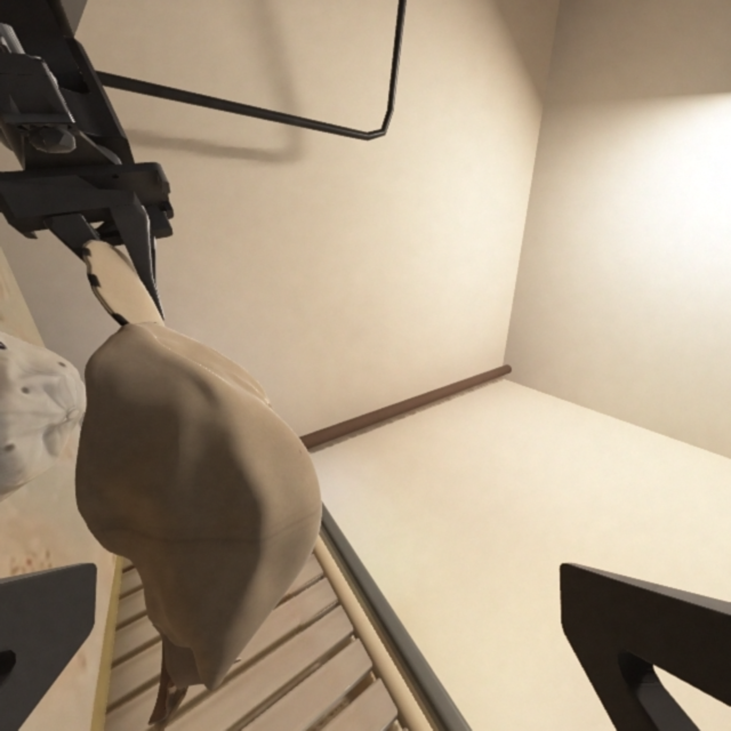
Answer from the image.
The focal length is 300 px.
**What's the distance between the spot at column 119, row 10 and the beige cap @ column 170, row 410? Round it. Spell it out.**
one hundred twenty centimetres

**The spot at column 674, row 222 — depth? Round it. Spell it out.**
one hundred thirty-one centimetres

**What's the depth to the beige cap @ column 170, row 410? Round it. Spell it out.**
twelve centimetres

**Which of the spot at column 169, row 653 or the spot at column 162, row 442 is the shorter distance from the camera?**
the spot at column 162, row 442

